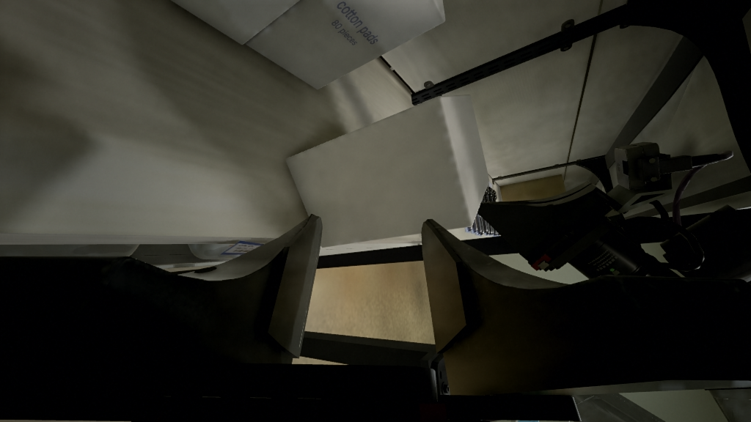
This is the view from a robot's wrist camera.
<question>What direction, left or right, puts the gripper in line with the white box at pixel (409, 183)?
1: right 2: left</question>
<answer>1</answer>
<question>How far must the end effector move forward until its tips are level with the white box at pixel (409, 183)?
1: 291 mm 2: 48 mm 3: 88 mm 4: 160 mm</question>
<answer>2</answer>
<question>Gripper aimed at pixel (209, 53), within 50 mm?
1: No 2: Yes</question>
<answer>1</answer>
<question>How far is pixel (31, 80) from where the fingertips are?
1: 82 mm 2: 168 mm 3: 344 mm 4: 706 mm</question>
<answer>2</answer>
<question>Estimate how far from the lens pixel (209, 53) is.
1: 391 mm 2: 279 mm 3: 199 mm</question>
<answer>3</answer>
